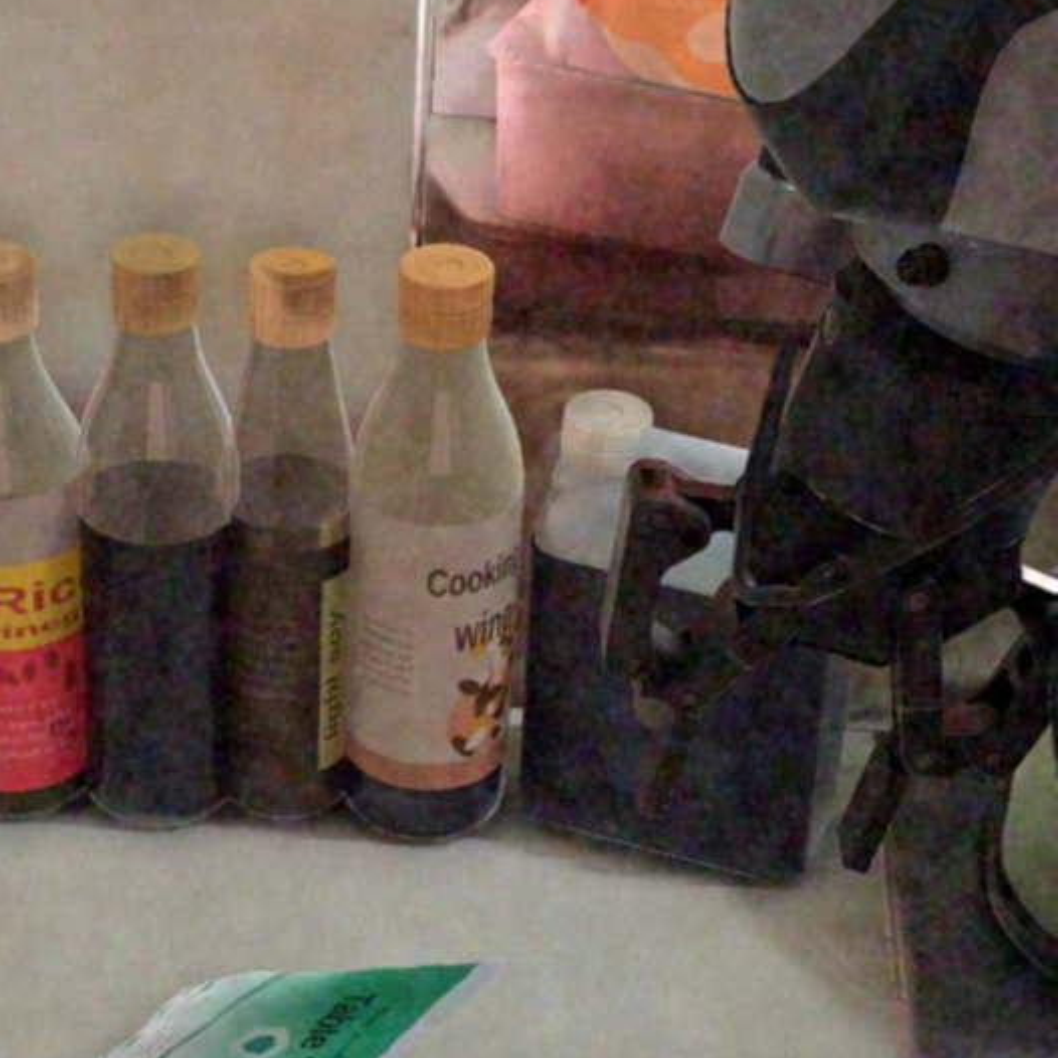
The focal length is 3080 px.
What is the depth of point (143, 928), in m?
1.172
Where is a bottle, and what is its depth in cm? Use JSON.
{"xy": [433, 580], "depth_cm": 114.8}
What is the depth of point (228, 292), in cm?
119.9
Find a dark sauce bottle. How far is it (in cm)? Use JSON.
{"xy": [165, 415], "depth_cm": 112.9}
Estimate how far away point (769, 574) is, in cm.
86.0
